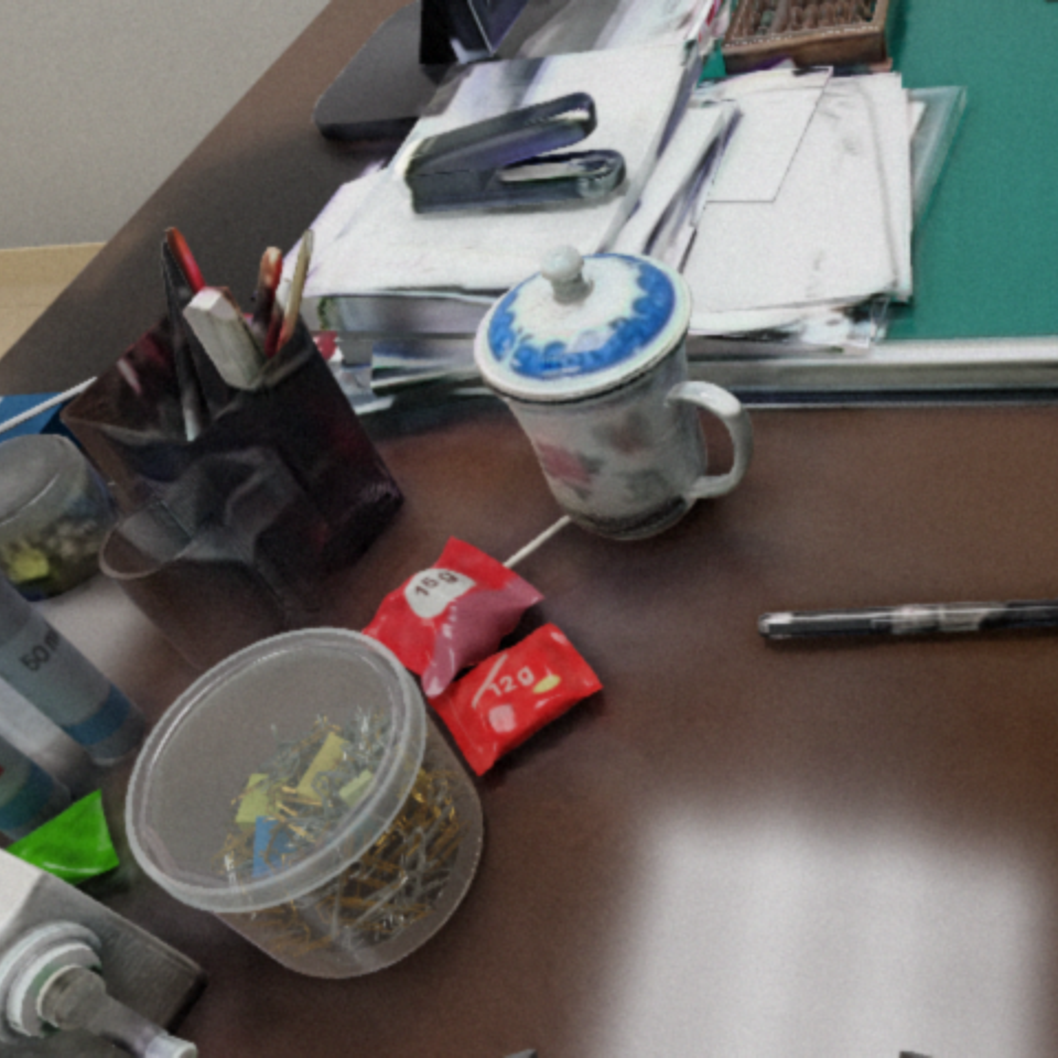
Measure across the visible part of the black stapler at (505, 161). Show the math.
Physical span ≈ 4.4 cm
Edge pixels: (492, 117), (519, 204)
Apparent span = √((519 - 492)² + (204 - 117)²) = 91 px
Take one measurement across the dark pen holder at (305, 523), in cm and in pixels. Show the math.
Physical span ≈ 13.9 cm
Edge pixels: (140, 337), (298, 610)
Apparent span = √((298 - 140)² + (610 - 337)²) = 315 px
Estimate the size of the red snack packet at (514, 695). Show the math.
Physical span ≈ 5.7 cm
Edge pixels: (454, 736), (577, 654)
Apparent span = √((577 - 454)² + (736 - 654)²) = 148 px
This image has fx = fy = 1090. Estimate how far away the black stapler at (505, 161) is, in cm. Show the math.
Distance = focal length × physical span / apparent span = 1090 × 4.4 / 91 = 52.7 cm
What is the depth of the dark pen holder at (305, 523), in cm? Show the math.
Distance = focal length × physical span / apparent span = 1090 × 13.9 / 315 = 48.1 cm
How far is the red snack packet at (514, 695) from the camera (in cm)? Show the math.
Distance = focal length × physical span / apparent span = 1090 × 5.7 / 148 = 42.0 cm
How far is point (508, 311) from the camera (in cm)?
42.6
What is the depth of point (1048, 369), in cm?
48.4
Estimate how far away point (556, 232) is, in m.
0.540
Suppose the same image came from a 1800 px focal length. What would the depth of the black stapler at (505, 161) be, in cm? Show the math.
Distance = focal length × physical span / apparent span = 1800 × 4.4 / 91 = 87.0 cm
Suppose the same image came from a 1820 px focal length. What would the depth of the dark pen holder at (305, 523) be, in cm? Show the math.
Distance = focal length × physical span / apparent span = 1820 × 13.9 / 315 = 80.3 cm
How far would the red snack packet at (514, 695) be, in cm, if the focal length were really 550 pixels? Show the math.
Distance = focal length × physical span / apparent span = 550 × 5.7 / 148 = 21.2 cm
